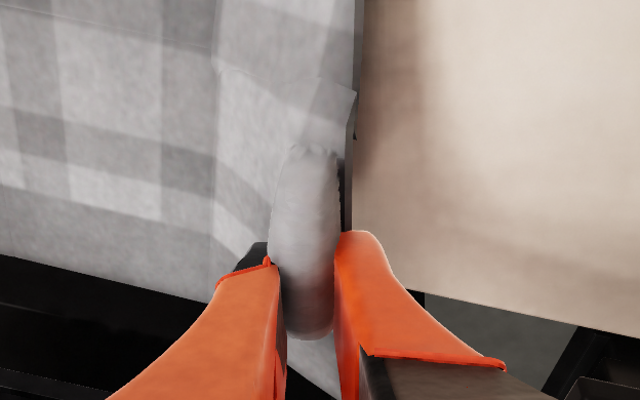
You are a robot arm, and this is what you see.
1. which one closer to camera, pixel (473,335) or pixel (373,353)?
Pixel (373,353)
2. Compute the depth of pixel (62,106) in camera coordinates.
Roughly 144 mm
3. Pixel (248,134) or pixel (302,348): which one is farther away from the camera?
Pixel (302,348)
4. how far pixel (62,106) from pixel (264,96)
Roughly 59 mm
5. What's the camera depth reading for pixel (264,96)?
Roughly 119 mm
